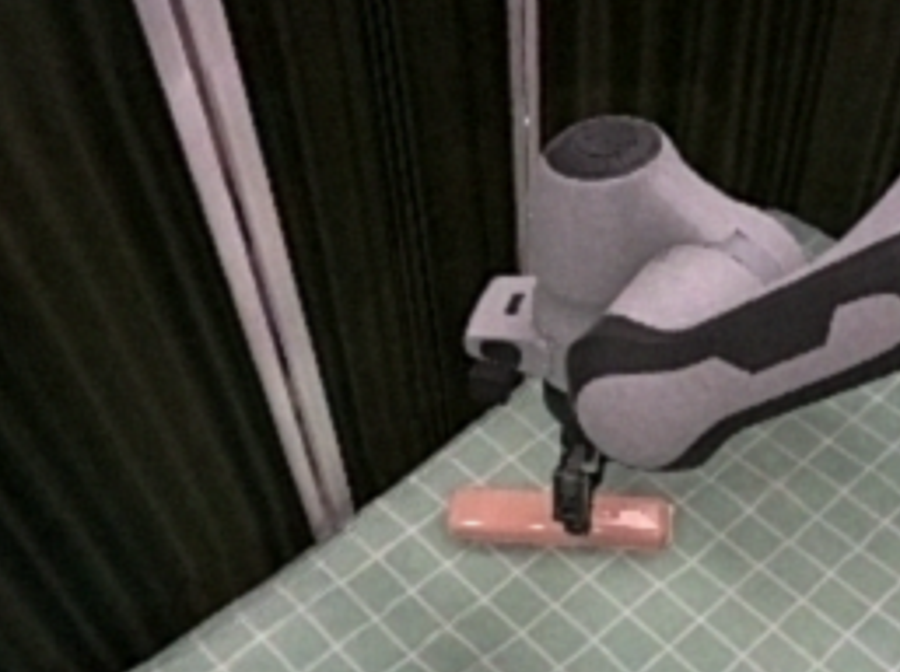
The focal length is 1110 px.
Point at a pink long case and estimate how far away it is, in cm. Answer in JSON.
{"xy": [495, 519], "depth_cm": 95.9}
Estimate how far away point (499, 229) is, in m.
1.32
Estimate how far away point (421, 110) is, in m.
1.13
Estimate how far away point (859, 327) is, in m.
0.51
